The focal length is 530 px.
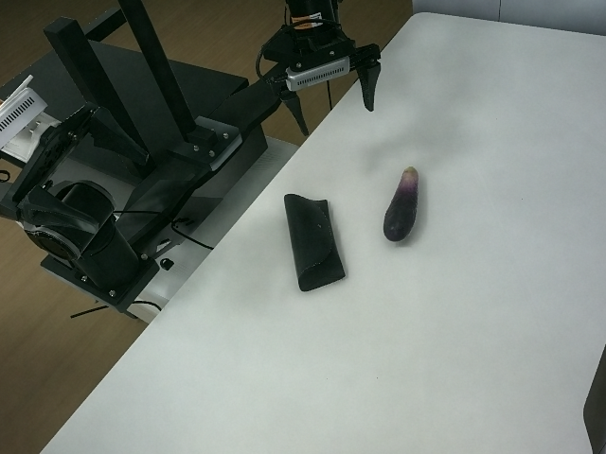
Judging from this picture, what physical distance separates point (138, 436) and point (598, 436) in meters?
0.61

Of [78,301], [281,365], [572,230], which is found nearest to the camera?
[281,365]

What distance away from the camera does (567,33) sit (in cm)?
107.2

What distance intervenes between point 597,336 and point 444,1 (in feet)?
2.69

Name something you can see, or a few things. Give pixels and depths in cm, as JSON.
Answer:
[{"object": "purple eggplant", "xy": [401, 210], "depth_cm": 79.9}, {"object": "black case", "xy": [307, 248], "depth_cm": 79.5}]

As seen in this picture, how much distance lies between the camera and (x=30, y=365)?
1.72 m

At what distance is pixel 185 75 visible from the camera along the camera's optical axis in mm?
1206

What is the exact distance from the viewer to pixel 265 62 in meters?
2.60

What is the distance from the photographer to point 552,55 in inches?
40.85

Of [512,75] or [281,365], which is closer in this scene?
[281,365]

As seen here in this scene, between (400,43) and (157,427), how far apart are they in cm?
91.1

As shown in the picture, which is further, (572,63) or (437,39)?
(437,39)

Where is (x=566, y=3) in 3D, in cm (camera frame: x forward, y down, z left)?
(104.0, -43.8, -51.6)

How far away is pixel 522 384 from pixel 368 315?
0.21 m

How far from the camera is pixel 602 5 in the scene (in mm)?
1007

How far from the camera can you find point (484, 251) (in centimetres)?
78.1

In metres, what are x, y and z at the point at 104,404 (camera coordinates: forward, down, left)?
(0.739, 0.248, 0.277)

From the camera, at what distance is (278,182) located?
958 millimetres
